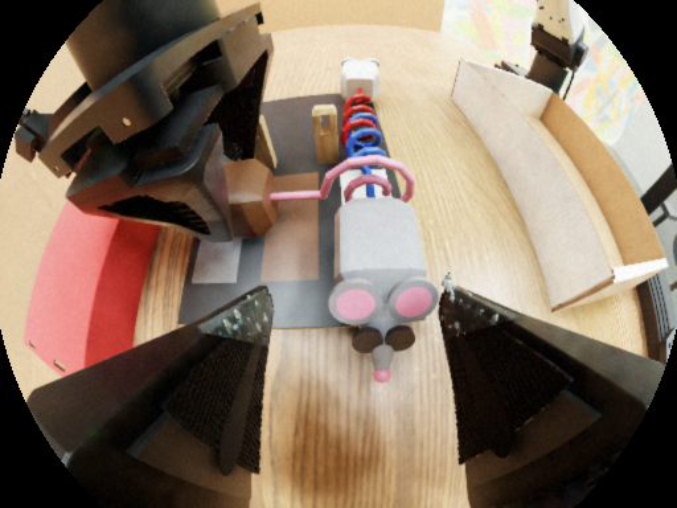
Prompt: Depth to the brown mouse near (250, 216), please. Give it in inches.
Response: 4.7

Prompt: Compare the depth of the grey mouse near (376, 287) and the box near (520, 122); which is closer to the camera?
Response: grey mouse

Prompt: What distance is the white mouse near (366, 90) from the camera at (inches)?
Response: 7.8

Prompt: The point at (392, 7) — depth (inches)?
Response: 17.8

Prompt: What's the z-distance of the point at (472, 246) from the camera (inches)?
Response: 5.6

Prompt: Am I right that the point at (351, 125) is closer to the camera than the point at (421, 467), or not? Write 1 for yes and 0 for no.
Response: 0

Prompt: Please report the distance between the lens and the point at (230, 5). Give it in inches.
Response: 16.0

